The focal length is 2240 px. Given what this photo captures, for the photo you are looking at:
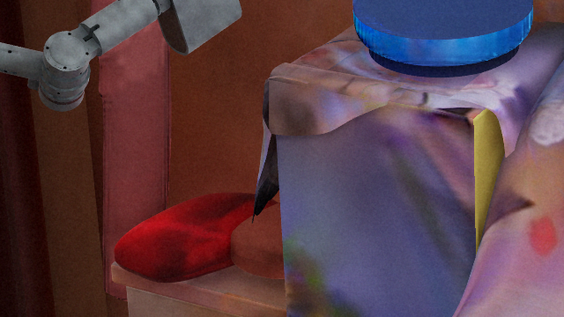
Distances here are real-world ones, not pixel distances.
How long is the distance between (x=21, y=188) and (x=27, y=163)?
0.035m

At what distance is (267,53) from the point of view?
2883mm

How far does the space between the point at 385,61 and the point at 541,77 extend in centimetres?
17.5

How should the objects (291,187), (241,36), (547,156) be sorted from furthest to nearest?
1. (241,36)
2. (291,187)
3. (547,156)

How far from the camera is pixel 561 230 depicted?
7.821 feet

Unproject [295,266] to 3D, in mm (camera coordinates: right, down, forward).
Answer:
(16, 126, 2607)

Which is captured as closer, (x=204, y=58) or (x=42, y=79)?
(x=42, y=79)

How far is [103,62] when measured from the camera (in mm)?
2821

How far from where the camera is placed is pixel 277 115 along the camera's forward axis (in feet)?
8.279

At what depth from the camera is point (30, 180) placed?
3005mm

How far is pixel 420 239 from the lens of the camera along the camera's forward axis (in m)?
2.490

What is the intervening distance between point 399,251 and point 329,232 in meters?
0.092

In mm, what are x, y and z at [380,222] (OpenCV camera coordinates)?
(110, 72, 2512)

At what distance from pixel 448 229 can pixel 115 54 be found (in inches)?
22.07

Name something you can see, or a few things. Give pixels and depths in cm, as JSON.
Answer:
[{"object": "red pouch", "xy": [157, 240], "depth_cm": 279.6}, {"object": "draped cloth cover", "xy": [296, 105], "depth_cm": 250.5}]

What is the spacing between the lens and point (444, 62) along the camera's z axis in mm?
2463

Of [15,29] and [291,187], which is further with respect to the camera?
[15,29]

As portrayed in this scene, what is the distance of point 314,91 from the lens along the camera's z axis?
248.7 centimetres
